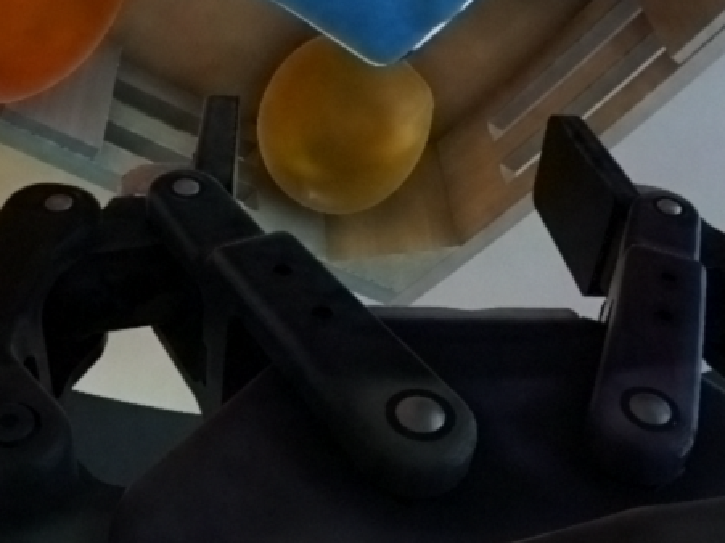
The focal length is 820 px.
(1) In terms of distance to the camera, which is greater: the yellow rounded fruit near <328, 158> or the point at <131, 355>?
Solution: point at <131, 355>
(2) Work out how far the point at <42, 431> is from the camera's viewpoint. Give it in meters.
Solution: 0.075
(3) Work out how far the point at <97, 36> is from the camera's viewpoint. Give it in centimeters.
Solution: 18.6
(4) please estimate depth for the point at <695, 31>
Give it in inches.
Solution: 8.2
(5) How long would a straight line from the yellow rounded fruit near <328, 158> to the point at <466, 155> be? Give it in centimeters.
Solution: 6.3
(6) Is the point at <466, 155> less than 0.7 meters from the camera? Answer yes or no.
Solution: Yes.
